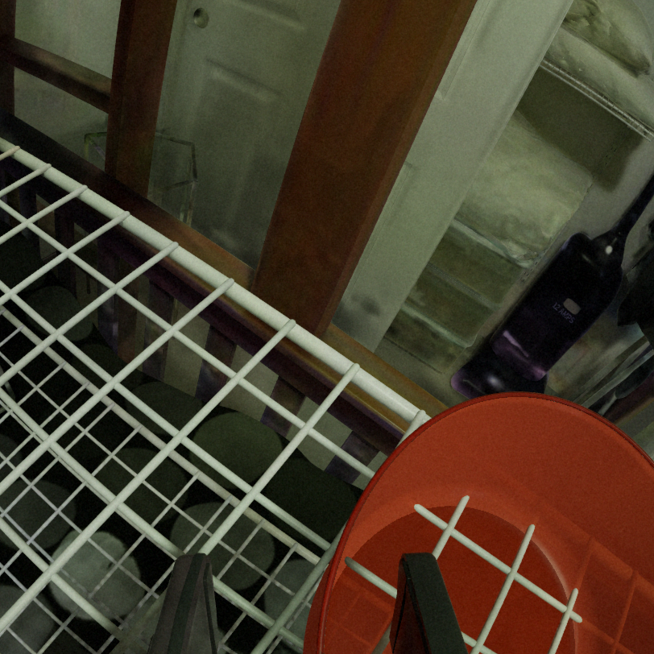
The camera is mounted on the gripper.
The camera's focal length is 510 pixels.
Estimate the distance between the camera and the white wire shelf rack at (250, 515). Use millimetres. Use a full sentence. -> The camera is 313 mm from the white wire shelf rack at (250, 515).
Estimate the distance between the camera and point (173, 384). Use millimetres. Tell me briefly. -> Roughly 1477 mm from the viewpoint.
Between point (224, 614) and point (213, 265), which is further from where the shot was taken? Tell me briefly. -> Point (213, 265) is the farther one.
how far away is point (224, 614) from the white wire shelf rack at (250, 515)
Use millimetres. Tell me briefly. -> That's roughly 172 mm.
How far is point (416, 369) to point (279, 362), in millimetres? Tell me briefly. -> approx 1406 mm
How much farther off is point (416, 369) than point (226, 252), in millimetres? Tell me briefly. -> Depth difference is 1331 mm.
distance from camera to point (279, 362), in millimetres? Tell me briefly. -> 522 mm from the camera.
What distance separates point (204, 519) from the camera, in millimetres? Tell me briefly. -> Approximately 475 mm.
